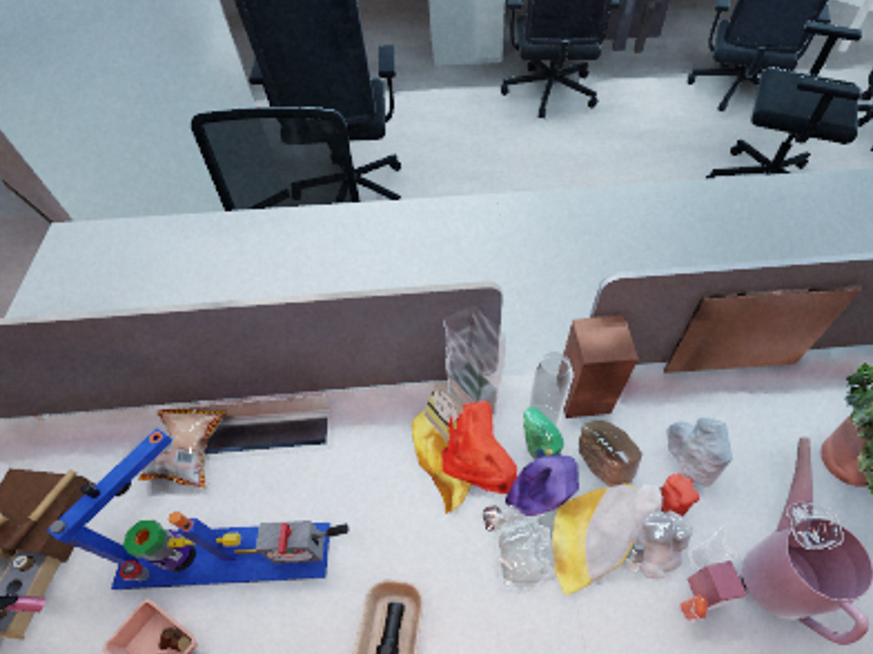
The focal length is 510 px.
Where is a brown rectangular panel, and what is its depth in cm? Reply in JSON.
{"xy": [758, 330], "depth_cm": 117.7}
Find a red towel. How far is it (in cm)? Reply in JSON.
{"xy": [473, 457], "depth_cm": 107.1}
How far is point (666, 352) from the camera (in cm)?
125.3
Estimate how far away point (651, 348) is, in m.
1.229
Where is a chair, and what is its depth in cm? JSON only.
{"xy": [286, 38], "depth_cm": 192.6}
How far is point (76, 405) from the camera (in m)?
1.193
